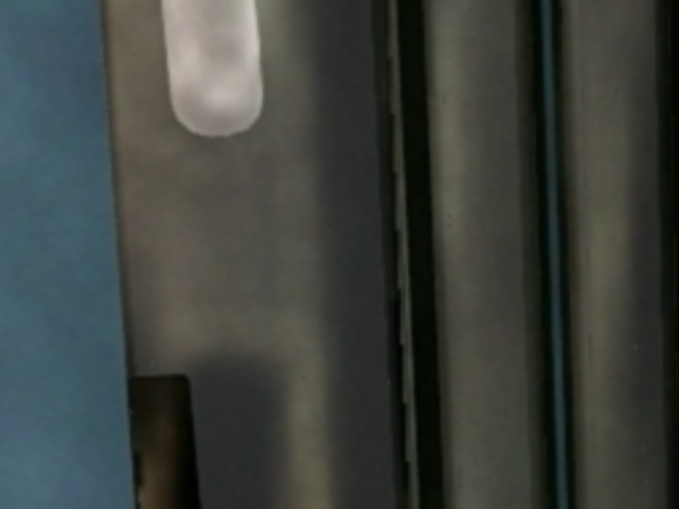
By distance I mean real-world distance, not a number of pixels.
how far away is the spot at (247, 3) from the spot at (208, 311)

20 mm

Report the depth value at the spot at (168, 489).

134 mm

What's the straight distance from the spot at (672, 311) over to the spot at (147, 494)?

36 mm

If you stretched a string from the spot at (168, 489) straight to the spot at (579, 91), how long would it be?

37 mm

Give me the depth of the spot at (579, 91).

128 mm

